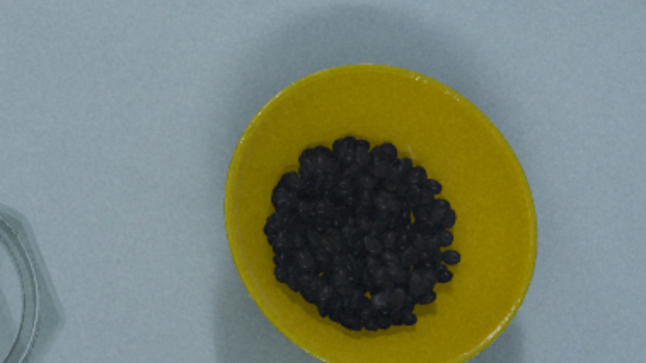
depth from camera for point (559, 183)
Estimated at 0.918 m.
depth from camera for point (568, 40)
Estimated at 0.945 m.
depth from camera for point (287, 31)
Estimated at 0.901 m.
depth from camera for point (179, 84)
Estimated at 0.876 m.
